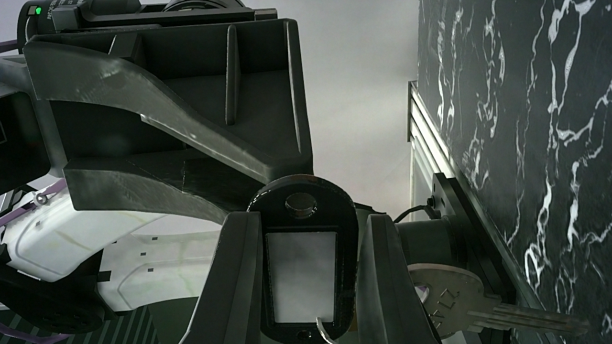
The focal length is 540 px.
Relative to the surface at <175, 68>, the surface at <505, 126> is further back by 21.1 centimeters.
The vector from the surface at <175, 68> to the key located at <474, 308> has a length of 14.1 centimeters.
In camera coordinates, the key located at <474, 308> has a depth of 12.4 centimeters.
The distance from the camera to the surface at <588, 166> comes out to 29.9 centimeters.
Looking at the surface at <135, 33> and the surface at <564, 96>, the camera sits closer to the surface at <135, 33>.
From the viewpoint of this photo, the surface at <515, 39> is 38.2 centimeters away.
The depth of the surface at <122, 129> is 22.3 centimeters.
